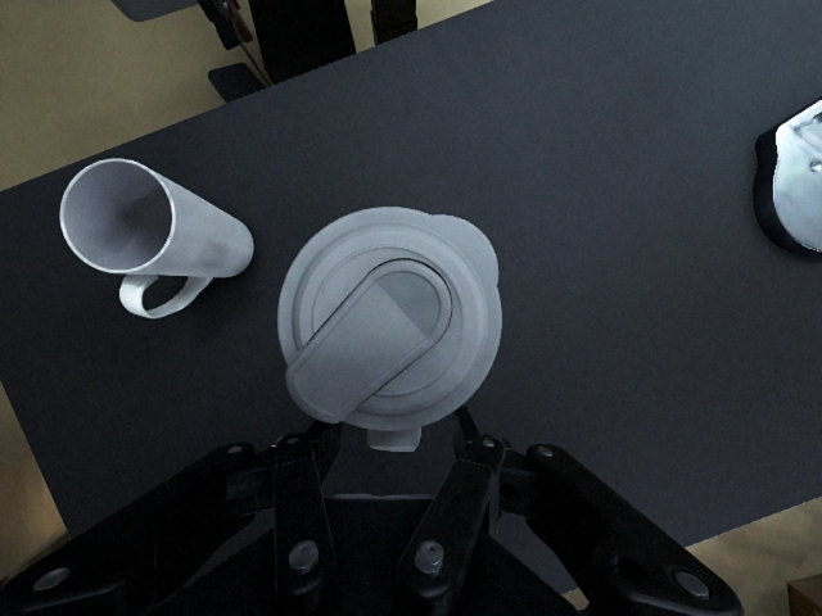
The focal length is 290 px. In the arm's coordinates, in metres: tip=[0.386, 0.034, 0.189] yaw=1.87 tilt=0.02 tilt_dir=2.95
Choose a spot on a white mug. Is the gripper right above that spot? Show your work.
White mug: pixel (117, 227)
Where the gripper would land: (403, 353)
Gap right in the picture ≈ -0.245 m
Gap up in the picture ≈ 0.128 m
Picture right, in the arm's axes = (cos(yaw), sin(yaw)) = (cos(1.87), sin(1.87)) = (-0.295, 0.956)
Picture up, in the arm's axes = (-sin(yaw), cos(yaw)) = (-0.956, -0.295)
Move = gap right × picture right + gap up × picture up = -0.245 × (-0.295, 0.956) + 0.128 × (-0.956, -0.295) = (-0.050, -0.272) m
Target = tip + move = (0.386, 0.034) + (-0.050, -0.272) = (0.336, -0.238) m
Length of the move = √((-0.050)² + (-0.272)²) = 0.277 m
Lined up (within 0.02 m)? 0.277 ≥ 0.02, so no
